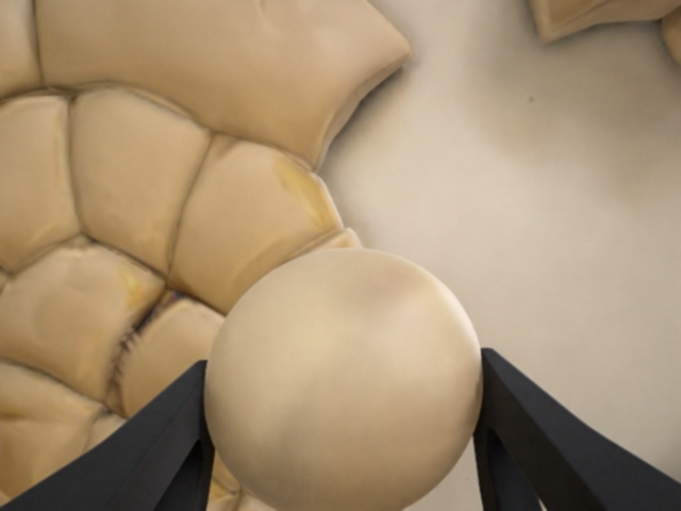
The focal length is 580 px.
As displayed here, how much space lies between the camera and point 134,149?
17.5 centimetres

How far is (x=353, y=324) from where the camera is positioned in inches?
3.60

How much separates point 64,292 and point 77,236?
18 millimetres

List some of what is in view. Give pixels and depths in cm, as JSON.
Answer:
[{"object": "dough portion", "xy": [138, 154], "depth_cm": 17.5}]

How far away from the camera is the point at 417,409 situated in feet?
0.298

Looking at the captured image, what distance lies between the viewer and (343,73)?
182 mm

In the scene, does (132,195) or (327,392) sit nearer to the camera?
(327,392)

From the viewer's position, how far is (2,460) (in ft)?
0.601

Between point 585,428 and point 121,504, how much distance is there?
59 mm

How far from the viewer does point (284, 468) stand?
91 mm

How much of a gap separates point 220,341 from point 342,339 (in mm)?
24

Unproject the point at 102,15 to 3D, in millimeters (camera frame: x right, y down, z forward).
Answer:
(-72, -72, 176)

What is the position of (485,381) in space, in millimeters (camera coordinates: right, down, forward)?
(26, 22, 103)

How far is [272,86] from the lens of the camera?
0.178m

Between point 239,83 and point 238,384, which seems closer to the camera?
point 238,384

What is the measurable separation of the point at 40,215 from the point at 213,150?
5.6 centimetres

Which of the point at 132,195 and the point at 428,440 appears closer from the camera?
the point at 428,440

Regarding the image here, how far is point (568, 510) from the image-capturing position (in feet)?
0.225
